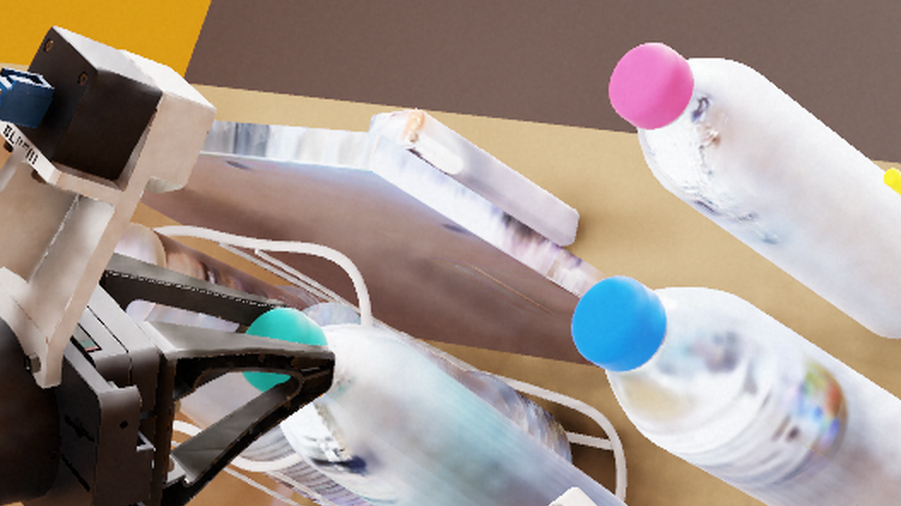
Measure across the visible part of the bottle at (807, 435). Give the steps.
Physical size ≈ 5.4 cm
Endpoints: (766, 504), (849, 367)
Apparent size = √((849 − 766)² + (504 − 367)²) = 160 px
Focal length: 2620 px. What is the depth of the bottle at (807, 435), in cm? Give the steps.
Distance = focal length × physical size / apparent size = 2620 × 5.4 / 160 = 88.4 cm
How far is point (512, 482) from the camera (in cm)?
87.1
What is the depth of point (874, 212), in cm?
93.8
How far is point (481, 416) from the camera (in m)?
0.861
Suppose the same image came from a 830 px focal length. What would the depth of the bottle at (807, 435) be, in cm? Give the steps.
Distance = focal length × physical size / apparent size = 830 × 5.4 / 160 = 28.0 cm
